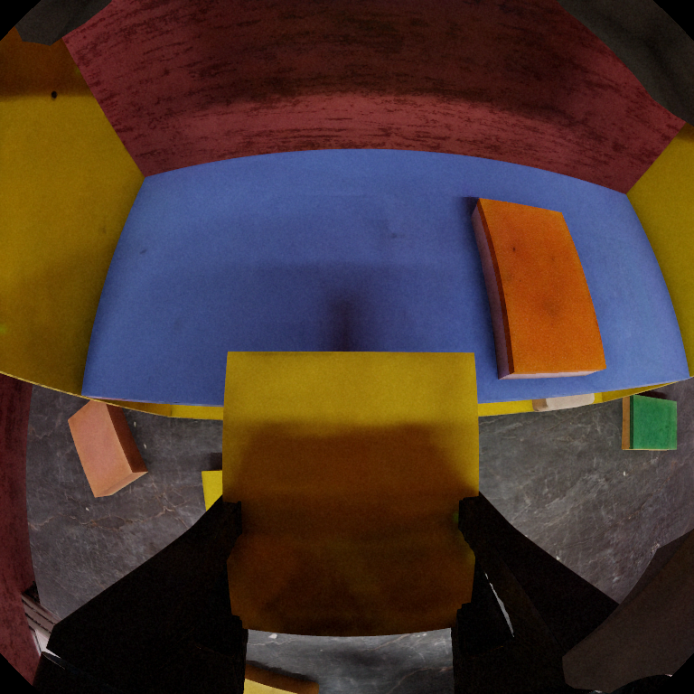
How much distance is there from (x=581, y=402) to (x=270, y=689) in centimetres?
44.7

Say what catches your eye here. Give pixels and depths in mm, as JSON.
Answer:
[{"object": "salmon-pink cleaning sponge", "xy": [103, 453], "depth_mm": 261}, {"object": "orange cleaning sponge", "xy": [554, 331], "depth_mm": 153}, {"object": "yellow cleaning sponge", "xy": [343, 450], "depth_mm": 79}, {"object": "green cleaning sponge", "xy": [661, 415], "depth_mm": 270}]

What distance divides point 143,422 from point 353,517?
326 millimetres

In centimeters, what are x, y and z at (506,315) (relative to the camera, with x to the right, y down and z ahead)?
(8.6, -1.7, 15.7)

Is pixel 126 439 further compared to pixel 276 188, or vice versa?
pixel 126 439

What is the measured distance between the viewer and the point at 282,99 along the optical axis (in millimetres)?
317

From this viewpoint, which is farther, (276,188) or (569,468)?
(569,468)

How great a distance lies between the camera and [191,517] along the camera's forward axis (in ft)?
0.891

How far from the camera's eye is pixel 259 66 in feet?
0.865

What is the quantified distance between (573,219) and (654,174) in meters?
0.130

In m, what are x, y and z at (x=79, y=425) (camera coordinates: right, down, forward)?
(-0.308, 0.090, 0.269)

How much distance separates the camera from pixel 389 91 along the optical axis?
0.305 metres

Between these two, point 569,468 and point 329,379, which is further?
point 569,468

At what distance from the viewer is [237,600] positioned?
67 millimetres

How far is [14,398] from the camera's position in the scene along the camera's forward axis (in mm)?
310

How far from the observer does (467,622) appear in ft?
0.206

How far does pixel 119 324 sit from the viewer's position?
18.0cm

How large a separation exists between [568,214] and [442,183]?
0.376 ft
